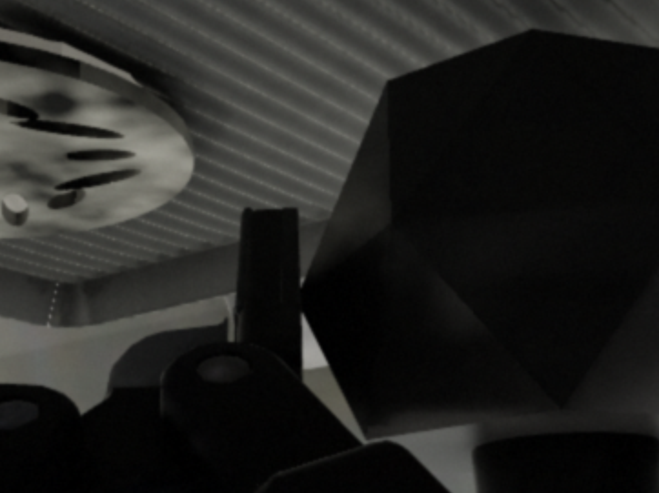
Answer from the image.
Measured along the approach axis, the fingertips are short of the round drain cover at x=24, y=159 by 0.049 m.
